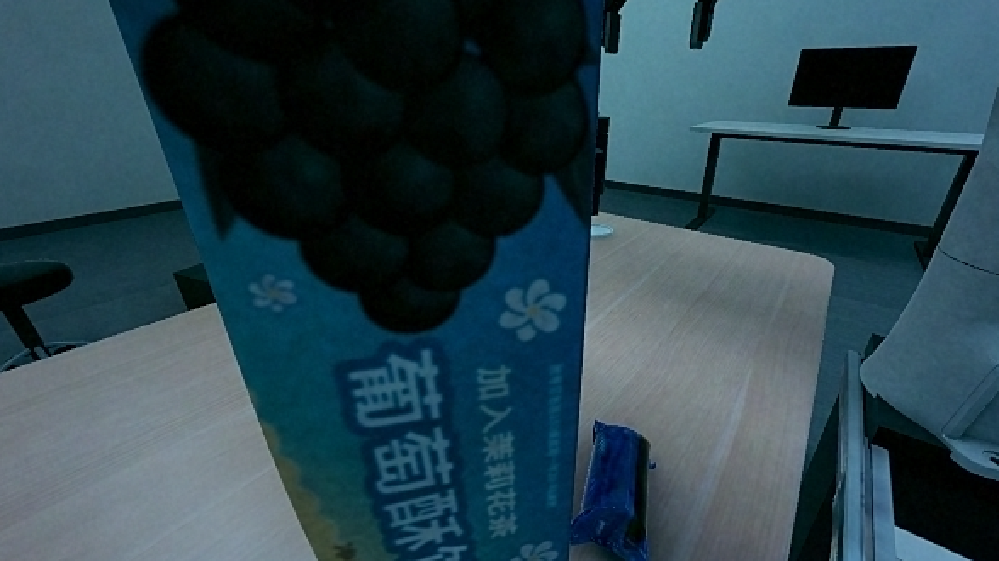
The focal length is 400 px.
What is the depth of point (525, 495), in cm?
8.8
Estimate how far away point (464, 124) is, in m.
0.054
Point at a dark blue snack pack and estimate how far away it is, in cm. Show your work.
Location: (626, 531)
Edges: (582, 496), (647, 507)
Span in pixels = √((647 − 582)² + (507 − 496)²) = 66 px
Physical span ≈ 4.2 cm
Distance from the camera = focal length × physical span ÷ span in pixels = 400 × 4.2 ÷ 66 = 25.5 cm
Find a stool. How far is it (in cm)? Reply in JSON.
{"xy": [4, 294], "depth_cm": 121.5}
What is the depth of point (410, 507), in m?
0.080
